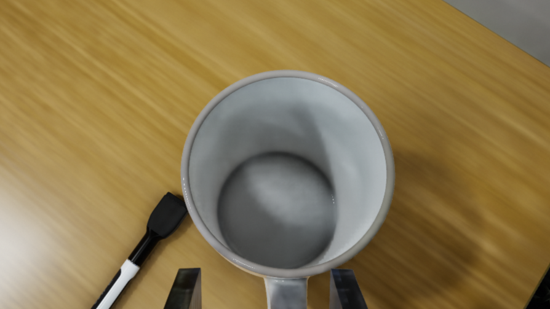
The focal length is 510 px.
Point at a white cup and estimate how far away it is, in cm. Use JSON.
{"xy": [293, 160], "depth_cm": 32.9}
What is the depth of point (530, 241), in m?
0.321
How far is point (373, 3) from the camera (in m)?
0.371
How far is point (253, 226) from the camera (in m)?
0.317
